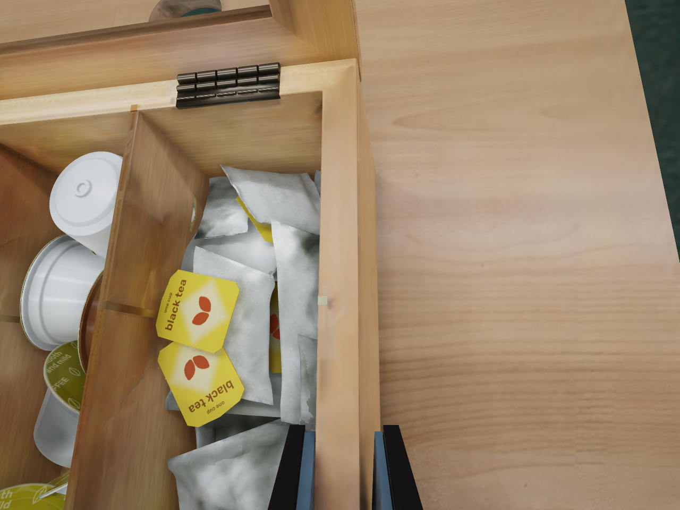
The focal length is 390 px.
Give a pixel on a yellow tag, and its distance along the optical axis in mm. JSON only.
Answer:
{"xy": [202, 385], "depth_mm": 137}

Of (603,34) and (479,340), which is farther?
(603,34)

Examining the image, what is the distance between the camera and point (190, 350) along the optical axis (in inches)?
5.52

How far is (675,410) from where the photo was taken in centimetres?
15.7

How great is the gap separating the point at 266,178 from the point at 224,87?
0.043 meters

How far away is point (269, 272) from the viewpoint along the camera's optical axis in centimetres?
14.7

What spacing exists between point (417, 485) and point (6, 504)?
0.486 ft

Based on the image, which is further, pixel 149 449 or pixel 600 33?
pixel 600 33

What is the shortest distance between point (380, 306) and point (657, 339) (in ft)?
0.381

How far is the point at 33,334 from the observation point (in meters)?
0.163

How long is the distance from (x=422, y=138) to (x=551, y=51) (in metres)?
0.082

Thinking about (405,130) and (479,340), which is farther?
(405,130)

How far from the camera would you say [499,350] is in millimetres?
173

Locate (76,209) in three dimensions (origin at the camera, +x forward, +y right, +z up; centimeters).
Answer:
(14.7, -9.8, 1.7)

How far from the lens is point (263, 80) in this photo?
0.131 m

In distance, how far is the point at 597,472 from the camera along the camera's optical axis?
0.513ft

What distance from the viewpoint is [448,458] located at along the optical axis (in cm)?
16.6

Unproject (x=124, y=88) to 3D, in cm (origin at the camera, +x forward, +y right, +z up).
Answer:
(14.2, -7.8, 6.0)
